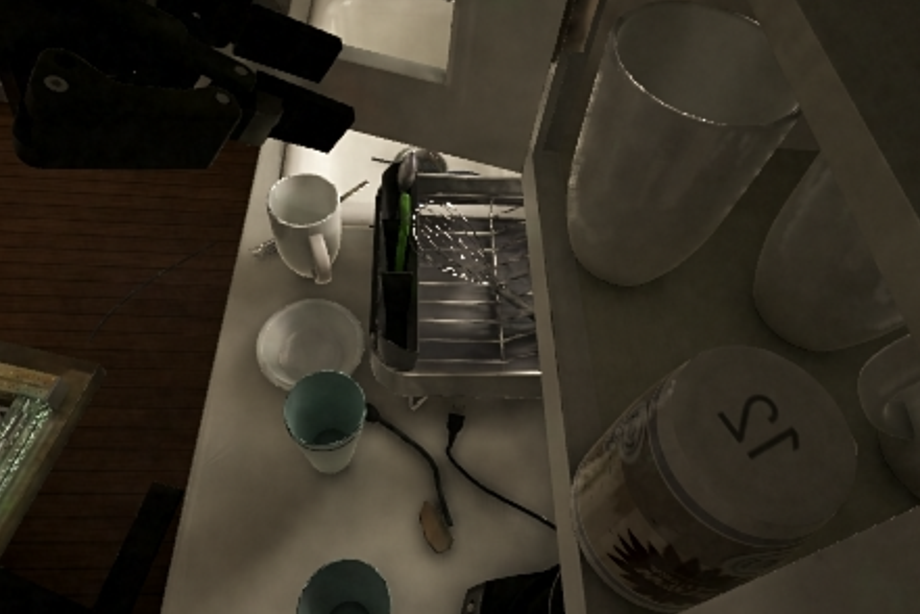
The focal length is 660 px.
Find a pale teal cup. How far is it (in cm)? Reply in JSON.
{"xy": [339, 397], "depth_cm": 78.4}
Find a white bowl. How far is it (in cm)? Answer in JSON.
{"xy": [297, 331], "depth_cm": 92.0}
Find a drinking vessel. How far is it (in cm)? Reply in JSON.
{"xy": [704, 107], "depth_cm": 37.6}
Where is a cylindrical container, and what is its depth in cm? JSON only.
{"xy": [676, 537], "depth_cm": 24.4}
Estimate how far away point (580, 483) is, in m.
0.31
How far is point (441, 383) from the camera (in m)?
0.81
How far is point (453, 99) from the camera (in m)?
0.42
